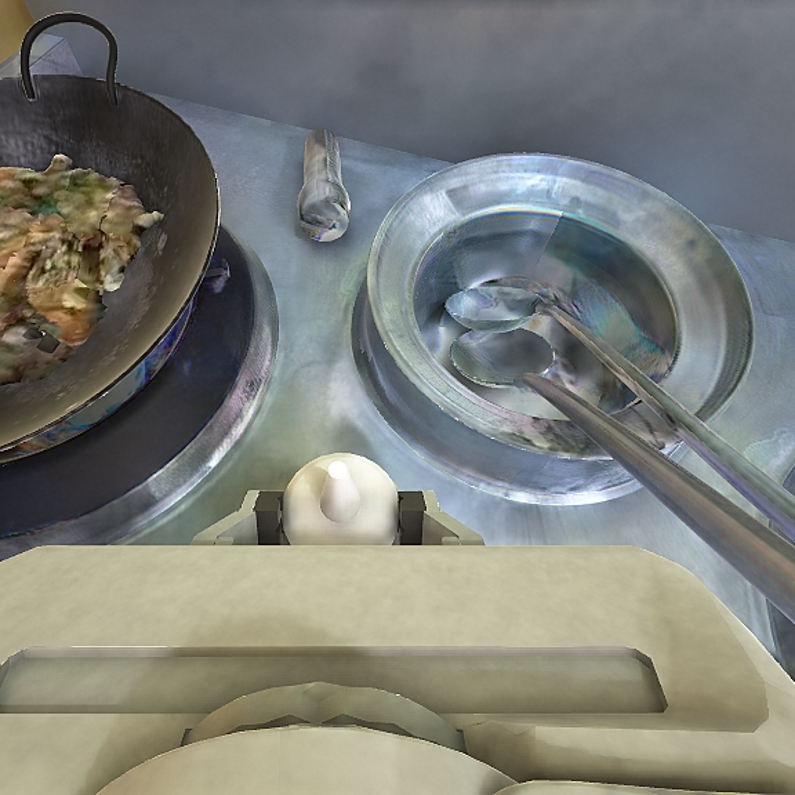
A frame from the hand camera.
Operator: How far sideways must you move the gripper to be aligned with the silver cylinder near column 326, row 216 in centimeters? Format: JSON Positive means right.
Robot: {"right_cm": -2.4}
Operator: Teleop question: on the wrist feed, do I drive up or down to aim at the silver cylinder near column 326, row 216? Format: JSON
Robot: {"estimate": "up"}
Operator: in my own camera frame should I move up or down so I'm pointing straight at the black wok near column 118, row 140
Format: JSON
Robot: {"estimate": "up"}
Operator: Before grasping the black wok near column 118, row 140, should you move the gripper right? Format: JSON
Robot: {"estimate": false}
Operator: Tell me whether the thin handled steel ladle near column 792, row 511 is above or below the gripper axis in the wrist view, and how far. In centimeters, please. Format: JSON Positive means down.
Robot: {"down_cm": 3.7}
